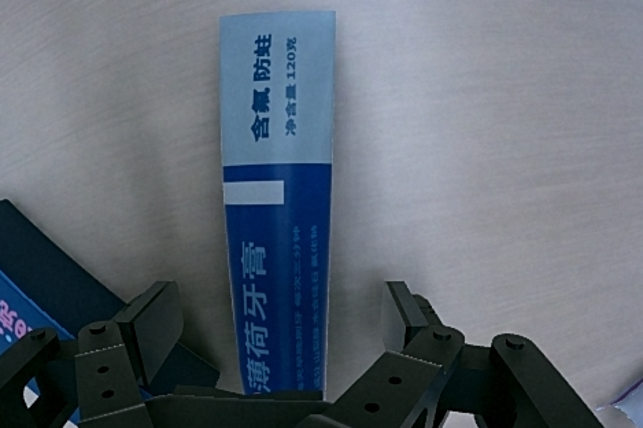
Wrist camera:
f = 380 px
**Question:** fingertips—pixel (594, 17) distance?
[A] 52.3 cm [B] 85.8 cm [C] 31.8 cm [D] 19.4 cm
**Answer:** D

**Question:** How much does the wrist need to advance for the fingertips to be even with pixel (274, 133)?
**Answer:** 0.7 cm

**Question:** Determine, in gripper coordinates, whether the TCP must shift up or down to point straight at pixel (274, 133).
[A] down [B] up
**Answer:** B

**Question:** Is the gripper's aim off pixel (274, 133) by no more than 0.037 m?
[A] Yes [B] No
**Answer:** B

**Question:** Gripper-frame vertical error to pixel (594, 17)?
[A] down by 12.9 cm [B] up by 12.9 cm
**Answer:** B

